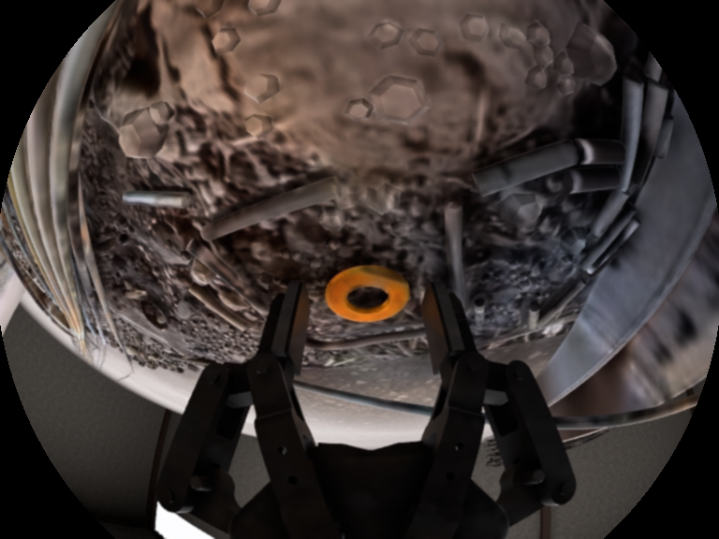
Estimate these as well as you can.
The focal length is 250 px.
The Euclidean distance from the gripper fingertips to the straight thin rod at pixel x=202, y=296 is 98 millimeters.
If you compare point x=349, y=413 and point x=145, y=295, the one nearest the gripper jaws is point x=145, y=295.
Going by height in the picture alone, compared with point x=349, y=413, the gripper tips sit higher.
